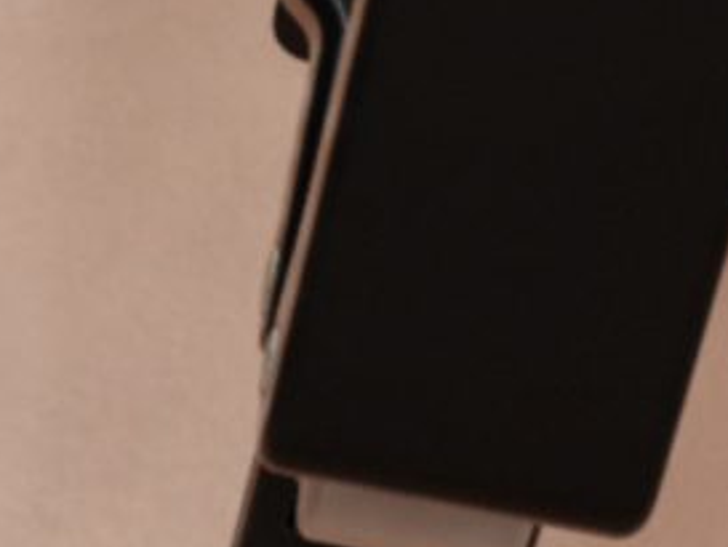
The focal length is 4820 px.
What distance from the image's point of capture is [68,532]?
0.524 meters

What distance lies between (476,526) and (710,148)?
0.045 metres

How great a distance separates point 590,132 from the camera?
310mm

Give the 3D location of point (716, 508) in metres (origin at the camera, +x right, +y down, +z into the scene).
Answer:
(0.039, 0.026, 0.527)

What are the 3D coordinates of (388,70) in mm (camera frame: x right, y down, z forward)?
(2, -13, 308)

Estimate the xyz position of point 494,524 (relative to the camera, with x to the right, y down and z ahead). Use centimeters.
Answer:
(0.9, 1.8, 34.4)

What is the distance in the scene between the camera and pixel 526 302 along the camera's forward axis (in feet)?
1.037

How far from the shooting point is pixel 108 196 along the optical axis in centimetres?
57.0

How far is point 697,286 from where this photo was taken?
31.5 centimetres

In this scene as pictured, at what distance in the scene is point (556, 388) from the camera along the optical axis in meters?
0.319

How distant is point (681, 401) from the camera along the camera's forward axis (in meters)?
0.320

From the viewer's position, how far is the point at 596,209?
313 millimetres

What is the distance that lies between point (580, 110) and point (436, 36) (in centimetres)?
1.1

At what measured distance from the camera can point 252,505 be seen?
0.362 meters
